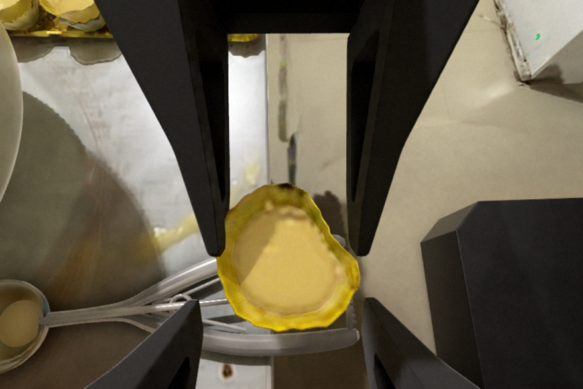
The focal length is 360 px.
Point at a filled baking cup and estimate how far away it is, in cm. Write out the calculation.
Location: (280, 245)
Endpoints: (236, 204), (324, 327)
Apparent span = √((324 − 236)² + (327 − 204)²) = 151 px
Actual span ≈ 4.4 cm
Depth = focal length × actual span / apparent span = 360 × 4.4 / 151 = 10.5 cm
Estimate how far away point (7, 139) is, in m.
0.15
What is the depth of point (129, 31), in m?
0.07
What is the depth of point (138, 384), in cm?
6.4
